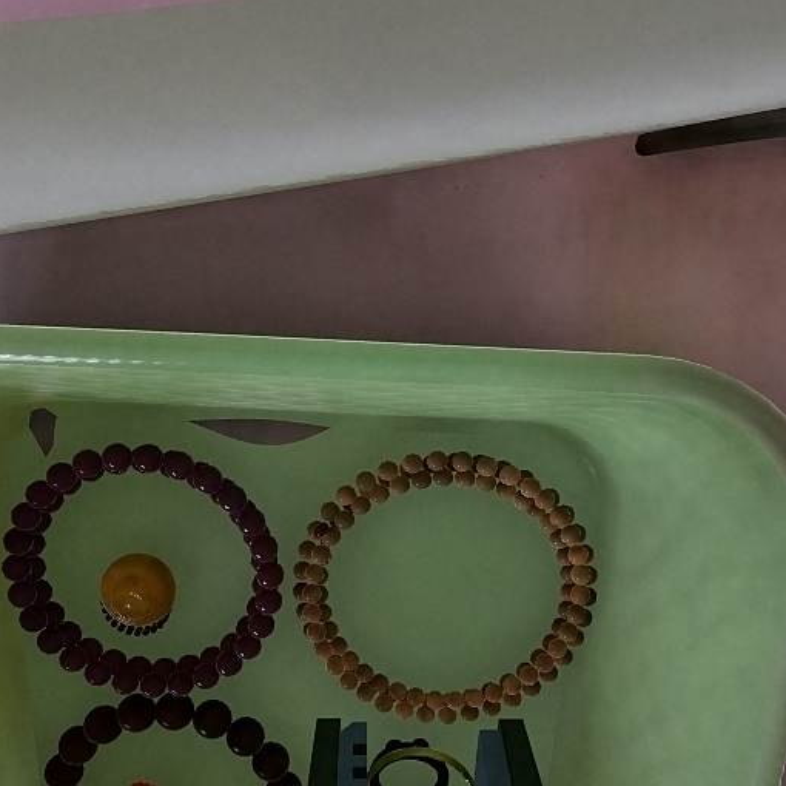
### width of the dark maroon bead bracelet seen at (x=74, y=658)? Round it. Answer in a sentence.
That'd be about 0.06 meters.

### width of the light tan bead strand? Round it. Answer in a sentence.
That'd be about 0.06 meters.

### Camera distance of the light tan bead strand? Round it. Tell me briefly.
0.17 meters or so.

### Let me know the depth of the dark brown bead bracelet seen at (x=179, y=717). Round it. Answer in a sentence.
The depth is 0.17 meters.

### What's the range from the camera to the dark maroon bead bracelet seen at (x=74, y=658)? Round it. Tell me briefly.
Depth: 0.17 meters.

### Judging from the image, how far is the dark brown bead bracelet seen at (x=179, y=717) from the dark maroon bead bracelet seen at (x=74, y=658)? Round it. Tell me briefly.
Looks like 0.03 meters.

